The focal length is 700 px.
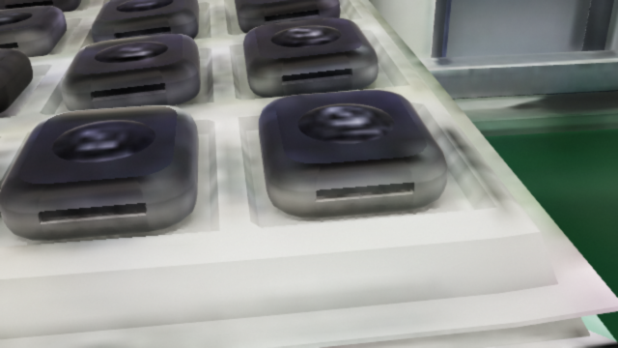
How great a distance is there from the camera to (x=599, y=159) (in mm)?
438

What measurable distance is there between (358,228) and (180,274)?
37 mm

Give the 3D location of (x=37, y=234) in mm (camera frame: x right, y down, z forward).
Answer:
(-55, 12, 143)

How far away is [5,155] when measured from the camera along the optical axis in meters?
0.174

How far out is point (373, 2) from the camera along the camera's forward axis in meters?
0.486

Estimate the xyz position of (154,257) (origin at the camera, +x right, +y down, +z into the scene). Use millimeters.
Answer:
(-30, 16, 135)

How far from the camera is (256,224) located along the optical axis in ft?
0.486

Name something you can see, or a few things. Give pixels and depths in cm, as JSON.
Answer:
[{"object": "watch case", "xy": [53, 188], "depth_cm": 14.1}]

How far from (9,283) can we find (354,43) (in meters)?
0.127

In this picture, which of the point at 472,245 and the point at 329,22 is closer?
the point at 472,245

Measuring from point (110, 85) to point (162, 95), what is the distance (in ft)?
0.049

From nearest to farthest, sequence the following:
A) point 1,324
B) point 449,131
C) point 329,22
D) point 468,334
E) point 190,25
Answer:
1. point 1,324
2. point 468,334
3. point 449,131
4. point 329,22
5. point 190,25

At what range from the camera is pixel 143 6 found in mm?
277

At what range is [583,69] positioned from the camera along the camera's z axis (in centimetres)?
50.1

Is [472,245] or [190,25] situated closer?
[472,245]

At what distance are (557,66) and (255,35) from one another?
12.90 inches

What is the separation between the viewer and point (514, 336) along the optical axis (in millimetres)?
153

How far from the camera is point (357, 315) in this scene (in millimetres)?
138
